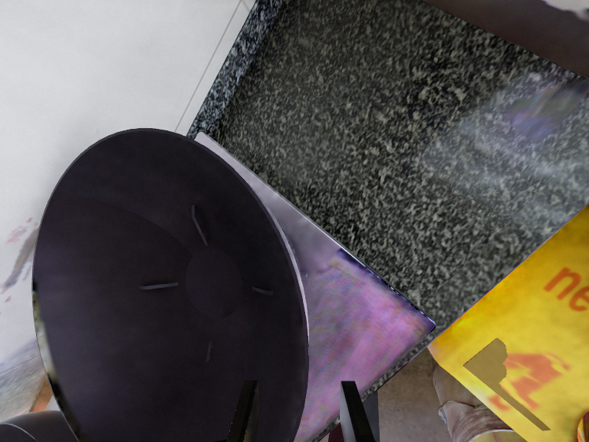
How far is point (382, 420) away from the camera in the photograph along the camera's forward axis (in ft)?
3.645

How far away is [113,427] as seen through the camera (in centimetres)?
23.3

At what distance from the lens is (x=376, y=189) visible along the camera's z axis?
0.344 m

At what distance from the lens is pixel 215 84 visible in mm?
367

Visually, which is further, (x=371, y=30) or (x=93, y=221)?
(x=371, y=30)

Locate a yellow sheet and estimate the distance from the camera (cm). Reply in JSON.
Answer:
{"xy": [495, 354], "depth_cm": 50.1}

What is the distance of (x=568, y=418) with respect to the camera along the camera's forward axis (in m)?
0.467

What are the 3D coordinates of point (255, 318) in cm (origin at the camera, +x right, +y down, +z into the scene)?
(-4.5, 11.1, 25.7)

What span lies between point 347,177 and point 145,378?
1.236ft

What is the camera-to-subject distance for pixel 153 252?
29.8cm

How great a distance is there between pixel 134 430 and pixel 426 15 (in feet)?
2.009

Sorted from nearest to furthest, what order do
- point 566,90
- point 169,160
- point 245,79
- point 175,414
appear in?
point 169,160
point 175,414
point 566,90
point 245,79

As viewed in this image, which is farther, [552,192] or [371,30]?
[371,30]

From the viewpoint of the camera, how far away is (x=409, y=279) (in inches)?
13.36

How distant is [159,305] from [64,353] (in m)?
0.097

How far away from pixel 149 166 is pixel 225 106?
239 millimetres

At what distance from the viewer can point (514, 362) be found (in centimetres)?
49.0

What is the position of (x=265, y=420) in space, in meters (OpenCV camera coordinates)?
(-0.024, 0.170, 0.191)
